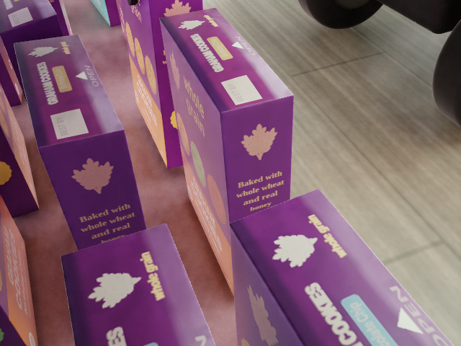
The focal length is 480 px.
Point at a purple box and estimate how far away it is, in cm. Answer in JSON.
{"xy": [52, 68], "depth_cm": 30.9}
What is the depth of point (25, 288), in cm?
39.5
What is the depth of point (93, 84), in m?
0.30
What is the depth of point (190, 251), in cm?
43.8
